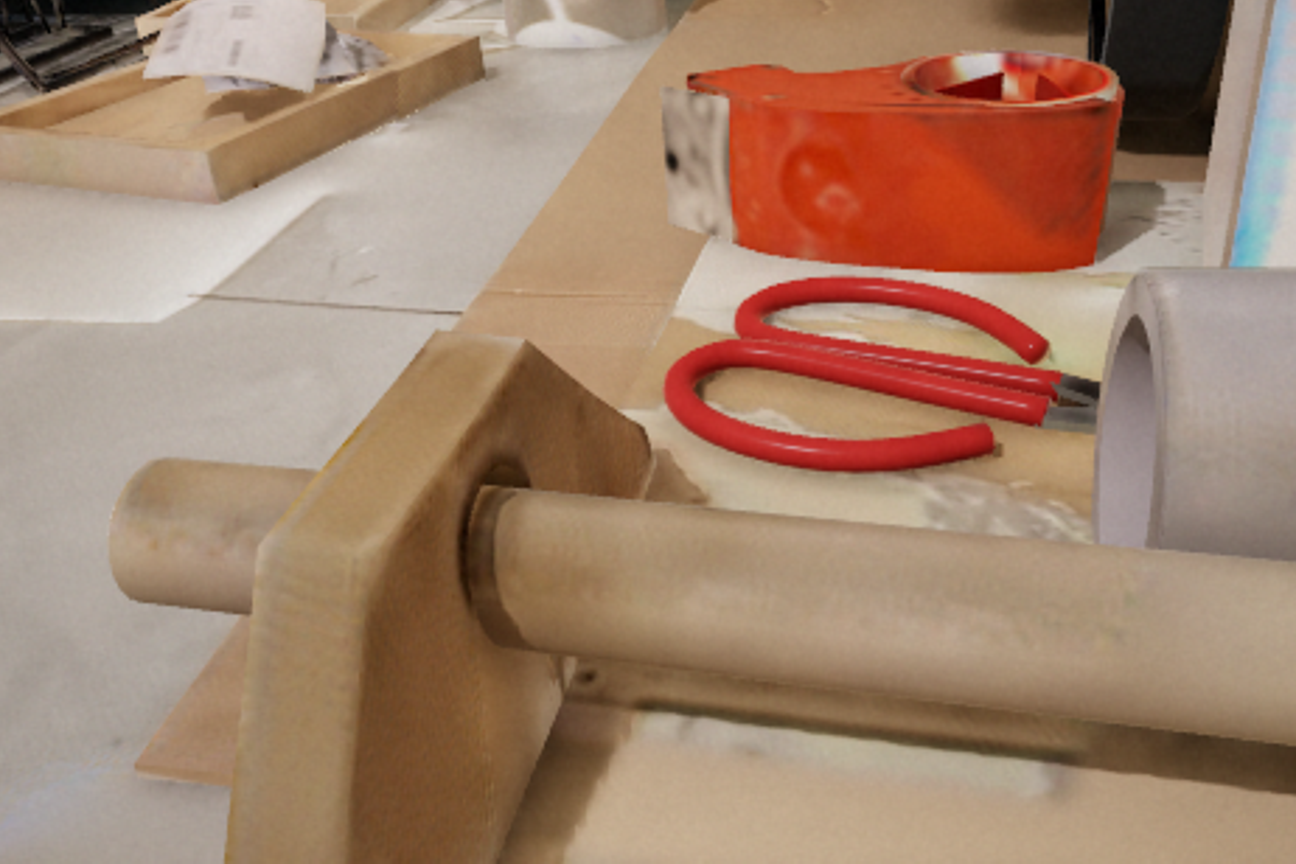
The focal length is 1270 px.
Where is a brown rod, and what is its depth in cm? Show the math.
Location: (1120, 649)
Edges: (925, 701), (941, 530)
Size in the image = sqrt((941 - 925)^2 + (701 - 530)^2) = 172 px
True size: about 2.9 cm
Depth = focal length * true size / size in the image = 1270 * 2.9 / 172 = 21.4 cm
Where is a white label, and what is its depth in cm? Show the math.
Location: (267, 37)
Edges: (161, 30), (324, 45)
Size in the image = sqrt((324 - 161)^2 + (45 - 30)^2) = 164 px
True size: about 8.9 cm
Depth = focal length * true size / size in the image = 1270 * 8.9 / 164 = 68.9 cm
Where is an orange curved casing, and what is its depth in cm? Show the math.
Location: (1014, 127)
Edges: (664, 162), (1112, 162)
Size in the image = 1112 - 664 = 448 px
True size: about 16.1 cm
Depth = focal length * true size / size in the image = 1270 * 16.1 / 448 = 45.6 cm
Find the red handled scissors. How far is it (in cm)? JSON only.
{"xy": [778, 354], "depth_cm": 38.1}
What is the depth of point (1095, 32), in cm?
63.9
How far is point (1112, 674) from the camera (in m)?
0.200
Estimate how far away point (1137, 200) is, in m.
0.498
